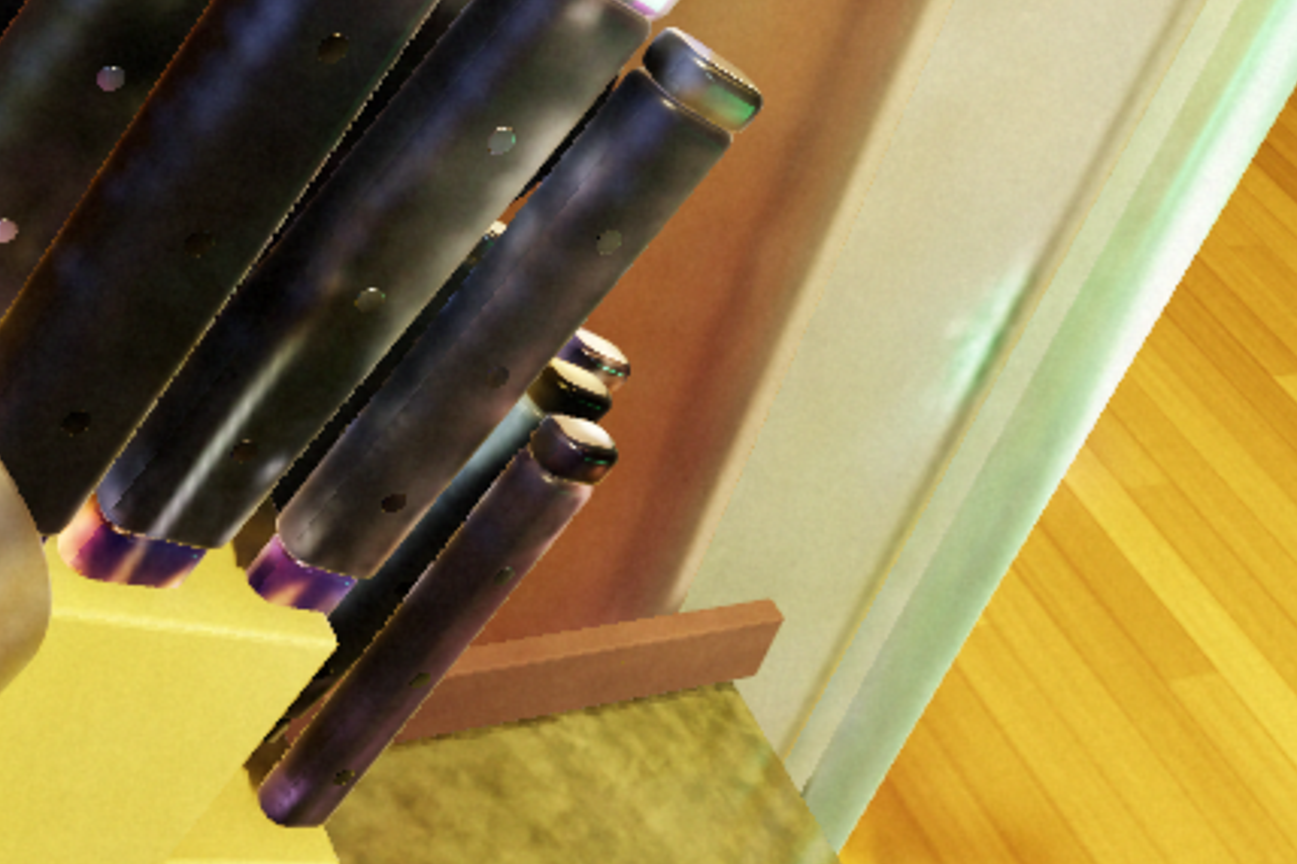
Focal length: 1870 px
### need width of the knife at [704, 95]
Report lengths in m. Number only.
0.018

### What's the range from the camera to the knife at [704, 95]? Report lengths in m. Number only.
0.254

